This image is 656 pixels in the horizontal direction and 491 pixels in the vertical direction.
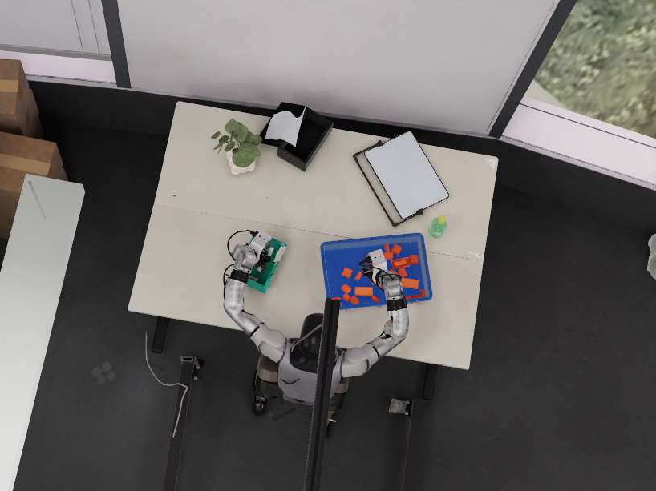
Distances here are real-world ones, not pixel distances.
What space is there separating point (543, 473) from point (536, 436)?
0.493ft

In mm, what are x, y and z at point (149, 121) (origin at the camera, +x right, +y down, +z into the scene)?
(-749, -522, 5382)

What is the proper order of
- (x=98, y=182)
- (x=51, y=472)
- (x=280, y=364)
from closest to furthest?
(x=280, y=364), (x=51, y=472), (x=98, y=182)

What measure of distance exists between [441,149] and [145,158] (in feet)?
4.58

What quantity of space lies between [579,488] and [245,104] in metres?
2.06

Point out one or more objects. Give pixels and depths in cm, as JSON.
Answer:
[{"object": "white tissue", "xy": [277, 130], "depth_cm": 465.4}, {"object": "whiteboard", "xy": [403, 151], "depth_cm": 473.8}, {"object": "green plant", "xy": [243, 163], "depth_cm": 446.4}, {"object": "blue bin", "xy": [344, 257], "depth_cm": 460.3}]

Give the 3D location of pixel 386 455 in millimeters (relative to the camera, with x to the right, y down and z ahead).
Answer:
(235, 848, 5189)

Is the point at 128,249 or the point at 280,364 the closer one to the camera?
the point at 280,364

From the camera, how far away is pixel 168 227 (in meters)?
4.59

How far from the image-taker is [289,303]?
454.0 cm

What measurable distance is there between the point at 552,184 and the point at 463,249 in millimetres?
918

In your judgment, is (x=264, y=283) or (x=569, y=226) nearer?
(x=264, y=283)

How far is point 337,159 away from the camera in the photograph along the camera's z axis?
471.4 centimetres

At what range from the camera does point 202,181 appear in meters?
4.65

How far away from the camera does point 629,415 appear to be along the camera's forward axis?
17.449 feet

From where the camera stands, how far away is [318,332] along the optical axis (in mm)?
4001

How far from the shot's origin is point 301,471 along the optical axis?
5143 mm

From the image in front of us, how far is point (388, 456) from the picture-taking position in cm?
518.9
